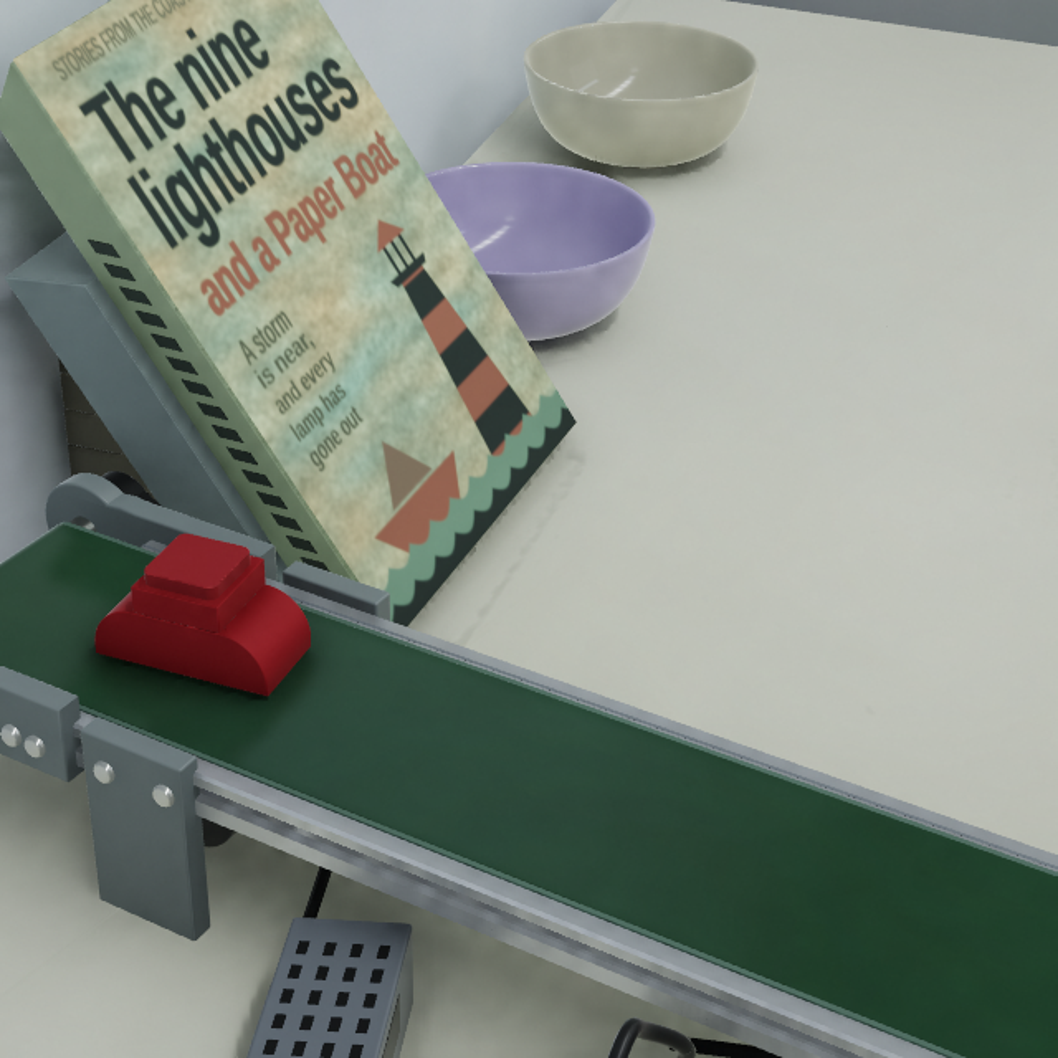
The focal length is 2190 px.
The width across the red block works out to 0.059 m.
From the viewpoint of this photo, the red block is 0.669 m away.
